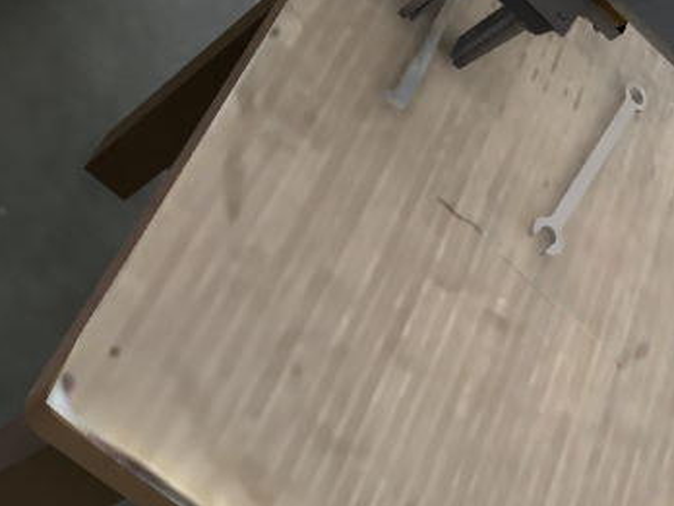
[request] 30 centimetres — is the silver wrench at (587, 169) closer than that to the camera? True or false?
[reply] false
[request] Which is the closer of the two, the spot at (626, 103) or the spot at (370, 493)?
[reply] the spot at (370, 493)
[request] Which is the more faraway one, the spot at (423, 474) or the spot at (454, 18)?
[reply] the spot at (454, 18)
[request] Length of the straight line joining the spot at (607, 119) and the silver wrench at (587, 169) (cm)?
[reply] 4.0 centimetres
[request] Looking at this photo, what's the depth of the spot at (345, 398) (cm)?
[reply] 49.5 centimetres
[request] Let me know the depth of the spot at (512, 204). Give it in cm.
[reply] 58.3 centimetres
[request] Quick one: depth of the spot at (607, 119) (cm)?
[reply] 64.3 centimetres
